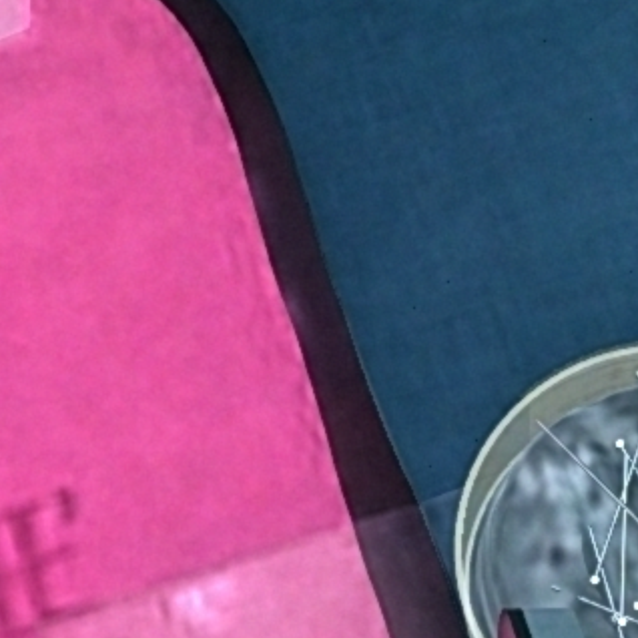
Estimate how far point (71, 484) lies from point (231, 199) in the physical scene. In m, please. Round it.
0.05m
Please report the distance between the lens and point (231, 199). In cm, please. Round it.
30cm
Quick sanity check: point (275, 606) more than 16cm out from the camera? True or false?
true
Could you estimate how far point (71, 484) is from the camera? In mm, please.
283mm
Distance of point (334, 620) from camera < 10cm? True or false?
false
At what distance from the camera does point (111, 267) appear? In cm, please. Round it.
29cm
